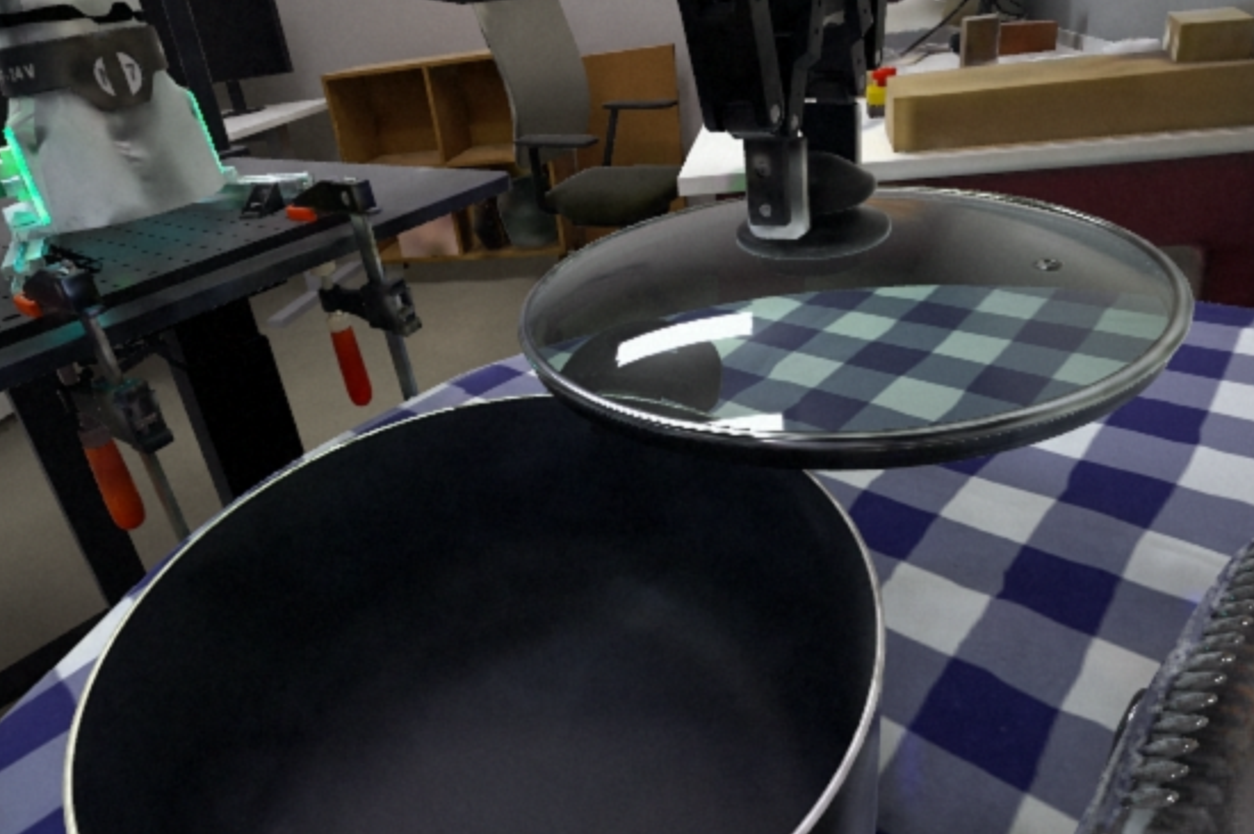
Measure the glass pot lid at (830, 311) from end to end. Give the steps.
Real span ≈ 23.2 cm
Edge pixels: (529, 295), (1187, 332)
Span in pixels = √((1187 - 529)² + (332 - 295)²) = 659 px
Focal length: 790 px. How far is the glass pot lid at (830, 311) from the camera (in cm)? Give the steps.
Distance from the camera = focal length × real span / span in pixels = 790 × 23.2 / 659 = 27.8 cm
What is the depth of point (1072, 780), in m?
0.275
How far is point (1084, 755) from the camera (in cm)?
28.2
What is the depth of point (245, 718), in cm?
31.6
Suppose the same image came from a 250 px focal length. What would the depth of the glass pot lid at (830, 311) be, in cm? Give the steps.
Distance from the camera = focal length × real span / span in pixels = 250 × 23.2 / 659 = 8.8 cm
